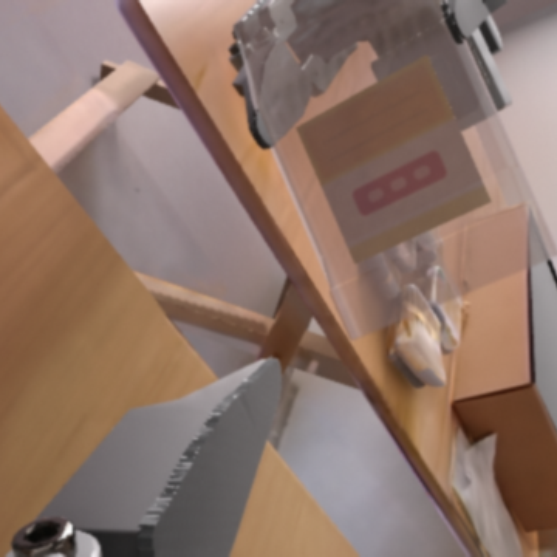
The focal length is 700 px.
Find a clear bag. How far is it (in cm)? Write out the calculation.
Pixel: (410, 109)
Opposite edges: (284, 182), (490, 97)
Apparent span = √((490 - 284)² + (182 - 97)²) = 223 px
True span ≈ 6.1 cm
Distance from the camera = focal length × true span / apparent span = 700 × 6.1 / 223 = 19.1 cm
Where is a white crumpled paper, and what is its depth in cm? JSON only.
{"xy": [471, 489], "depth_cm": 65.8}
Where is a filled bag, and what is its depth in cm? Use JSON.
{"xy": [418, 353], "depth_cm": 58.4}
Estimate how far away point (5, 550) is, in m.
0.241
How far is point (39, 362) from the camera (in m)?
0.274
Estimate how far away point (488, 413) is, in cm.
71.5
